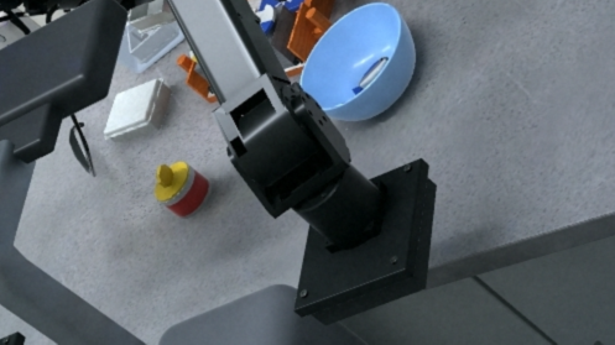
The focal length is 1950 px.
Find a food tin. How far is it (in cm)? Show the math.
Position in the image: (183, 203)
Edges: (172, 211), (202, 177)
Size in pixels = √((202 − 172)² + (211 − 177)²) = 45 px
Physical size ≈ 4.9 cm
Depth = focal length × physical size ÷ size in pixels = 1950 × 4.9 ÷ 45 = 212.3 cm
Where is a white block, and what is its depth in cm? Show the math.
Position in the image: (146, 114)
Edges: (106, 124), (169, 100)
Size in pixels = √((169 − 106)² + (124 − 100)²) = 67 px
Physical size ≈ 8.1 cm
Depth = focal length × physical size ÷ size in pixels = 1950 × 8.1 ÷ 67 = 235.7 cm
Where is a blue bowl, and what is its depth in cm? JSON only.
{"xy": [352, 47], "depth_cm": 199.8}
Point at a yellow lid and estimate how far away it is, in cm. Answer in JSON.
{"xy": [177, 176], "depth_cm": 206.5}
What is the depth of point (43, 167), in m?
2.37
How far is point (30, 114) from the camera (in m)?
1.76
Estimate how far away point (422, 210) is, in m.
1.61
